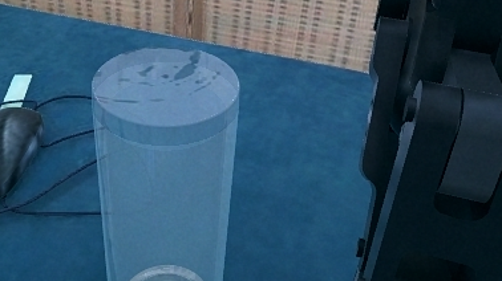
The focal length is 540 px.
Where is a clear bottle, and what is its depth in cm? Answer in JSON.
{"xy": [170, 188], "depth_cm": 23.3}
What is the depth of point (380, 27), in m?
0.15
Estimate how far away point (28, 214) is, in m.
0.42
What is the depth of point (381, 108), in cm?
14.2
